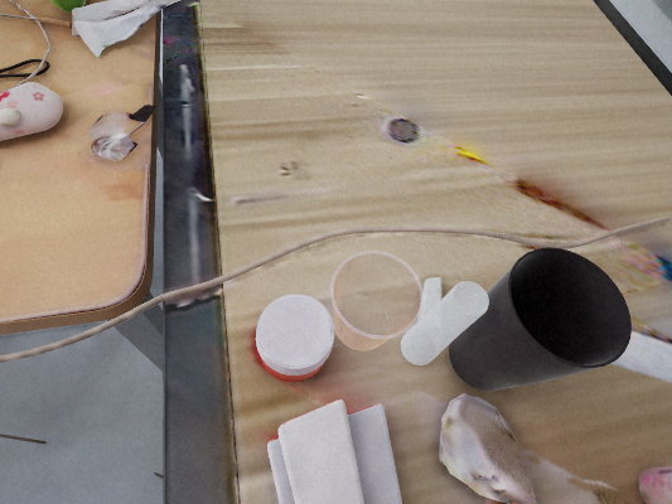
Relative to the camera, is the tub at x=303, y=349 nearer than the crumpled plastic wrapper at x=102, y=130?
Yes.
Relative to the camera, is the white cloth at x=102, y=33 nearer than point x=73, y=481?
Yes.
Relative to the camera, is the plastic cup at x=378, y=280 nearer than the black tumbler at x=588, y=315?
No.
